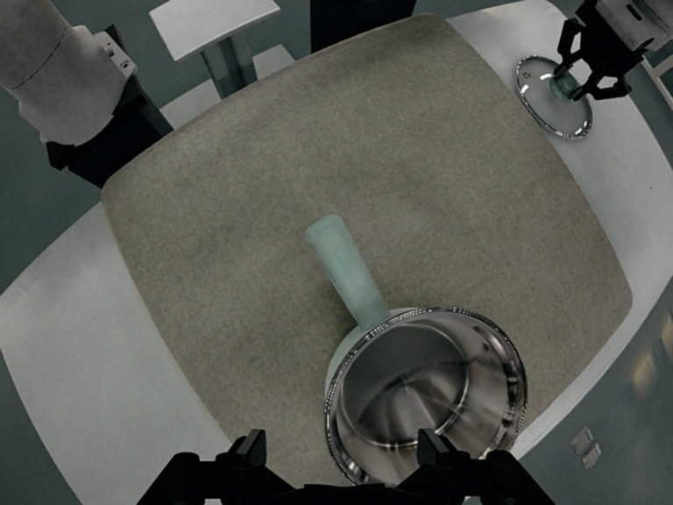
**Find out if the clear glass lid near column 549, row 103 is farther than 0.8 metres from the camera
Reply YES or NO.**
NO

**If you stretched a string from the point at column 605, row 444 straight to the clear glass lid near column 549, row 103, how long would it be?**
1.701 metres

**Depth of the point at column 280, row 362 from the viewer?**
0.310 metres

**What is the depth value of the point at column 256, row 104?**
0.347 metres

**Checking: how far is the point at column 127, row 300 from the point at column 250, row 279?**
0.176 metres

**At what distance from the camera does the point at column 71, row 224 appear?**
1.122 metres

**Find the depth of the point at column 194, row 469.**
0.109 metres

